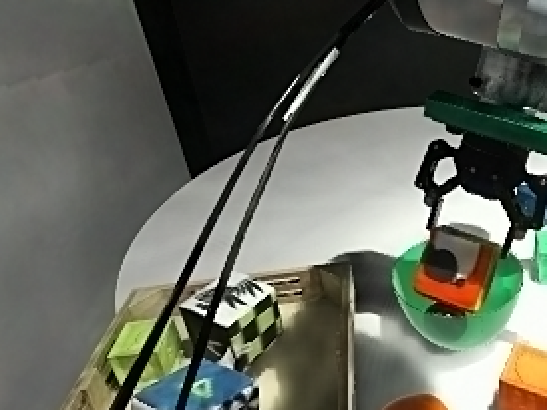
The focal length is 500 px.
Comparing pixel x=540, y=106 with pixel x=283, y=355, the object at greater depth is pixel x=283, y=355.
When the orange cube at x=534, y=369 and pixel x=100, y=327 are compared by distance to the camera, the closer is the orange cube at x=534, y=369.
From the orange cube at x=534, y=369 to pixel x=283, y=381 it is 0.275 m.
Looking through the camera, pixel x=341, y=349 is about 0.537 m away.
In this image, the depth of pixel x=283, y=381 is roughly 0.592 m.
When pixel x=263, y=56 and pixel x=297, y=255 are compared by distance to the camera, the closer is pixel x=297, y=255.
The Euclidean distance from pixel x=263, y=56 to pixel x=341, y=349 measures 1.126 m.
